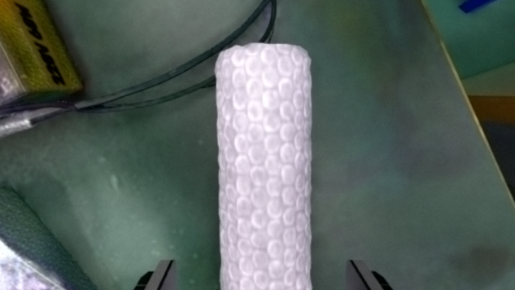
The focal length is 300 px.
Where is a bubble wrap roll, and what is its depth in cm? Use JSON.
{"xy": [258, 172], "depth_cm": 18.3}
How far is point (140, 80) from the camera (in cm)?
24.6
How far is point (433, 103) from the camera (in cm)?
24.5
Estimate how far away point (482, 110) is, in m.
0.727
